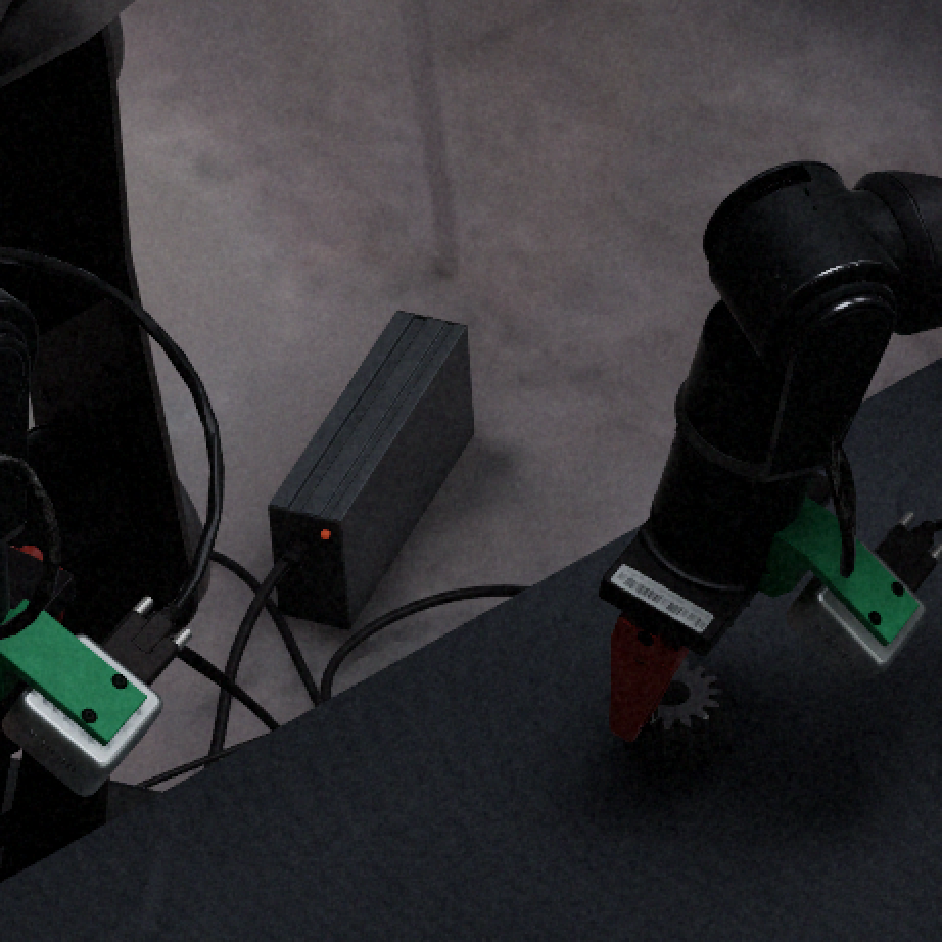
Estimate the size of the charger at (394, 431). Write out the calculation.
Physical size ≈ 23.7 cm
Edges: (280, 612), (462, 325)
Size in the image = √((462 − 280)² + (612 − 325)²) = 340 px
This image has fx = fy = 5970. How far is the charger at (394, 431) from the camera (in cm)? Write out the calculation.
Distance from the camera = focal length × physical size ÷ size in the image = 5970 × 23.7 ÷ 340 = 416.1 cm
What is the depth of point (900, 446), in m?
2.607
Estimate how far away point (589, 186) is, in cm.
426.6
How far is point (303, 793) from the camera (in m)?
2.470
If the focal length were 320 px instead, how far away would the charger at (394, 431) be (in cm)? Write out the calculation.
Distance from the camera = focal length × physical size ÷ size in the image = 320 × 23.7 ÷ 340 = 22.3 cm
